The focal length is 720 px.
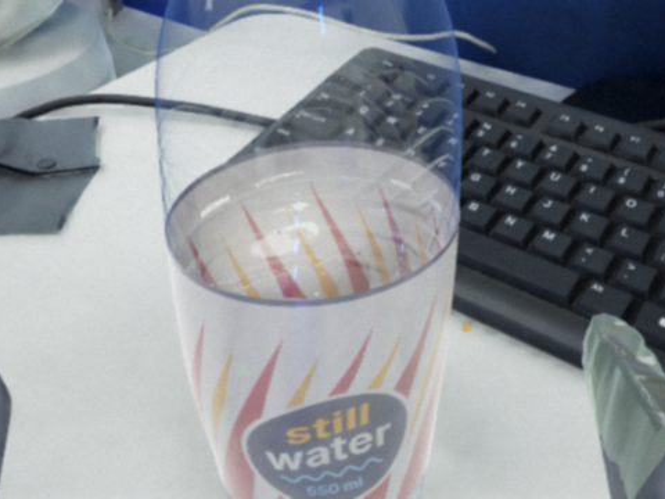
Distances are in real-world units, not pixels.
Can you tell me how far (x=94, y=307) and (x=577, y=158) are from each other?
0.243 m

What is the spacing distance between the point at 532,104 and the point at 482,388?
0.181 m

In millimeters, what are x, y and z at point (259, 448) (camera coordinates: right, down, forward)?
(-18, 50, 184)

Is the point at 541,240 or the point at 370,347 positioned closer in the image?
the point at 370,347

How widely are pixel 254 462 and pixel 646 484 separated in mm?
117

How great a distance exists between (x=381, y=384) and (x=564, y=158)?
0.725 feet

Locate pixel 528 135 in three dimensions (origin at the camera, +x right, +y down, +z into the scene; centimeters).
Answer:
(10.2, -6.0, 37.3)

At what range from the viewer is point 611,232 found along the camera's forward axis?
1.062 ft

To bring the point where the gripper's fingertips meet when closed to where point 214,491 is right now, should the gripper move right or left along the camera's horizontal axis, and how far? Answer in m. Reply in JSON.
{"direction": "left", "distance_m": 0.037}

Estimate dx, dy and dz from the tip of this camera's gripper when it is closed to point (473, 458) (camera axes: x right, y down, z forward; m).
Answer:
(0.056, 0.057, 0.154)

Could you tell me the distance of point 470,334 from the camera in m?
0.312

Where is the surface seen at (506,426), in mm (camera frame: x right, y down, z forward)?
(67, 68, 274)

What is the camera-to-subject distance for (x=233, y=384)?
171 millimetres

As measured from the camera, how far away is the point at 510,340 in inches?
12.15

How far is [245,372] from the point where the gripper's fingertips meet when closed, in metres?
0.059

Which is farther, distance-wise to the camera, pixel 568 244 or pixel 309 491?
pixel 568 244

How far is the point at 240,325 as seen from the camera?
15.6 cm

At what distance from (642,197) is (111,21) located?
0.574m

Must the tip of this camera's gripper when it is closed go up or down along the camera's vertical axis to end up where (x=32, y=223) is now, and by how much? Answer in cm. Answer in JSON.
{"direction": "up", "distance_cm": 3.2}

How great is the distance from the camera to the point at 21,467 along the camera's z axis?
266 mm

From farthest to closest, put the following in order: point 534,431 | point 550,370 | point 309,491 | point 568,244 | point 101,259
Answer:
point 101,259
point 568,244
point 550,370
point 534,431
point 309,491

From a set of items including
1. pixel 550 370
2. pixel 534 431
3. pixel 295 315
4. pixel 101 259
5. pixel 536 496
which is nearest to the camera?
pixel 295 315

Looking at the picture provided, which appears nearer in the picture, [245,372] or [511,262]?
[245,372]

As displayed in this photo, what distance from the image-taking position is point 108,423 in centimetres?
28.0

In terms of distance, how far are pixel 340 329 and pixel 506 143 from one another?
24.3 centimetres

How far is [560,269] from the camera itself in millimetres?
307

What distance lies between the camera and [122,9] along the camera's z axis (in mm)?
750
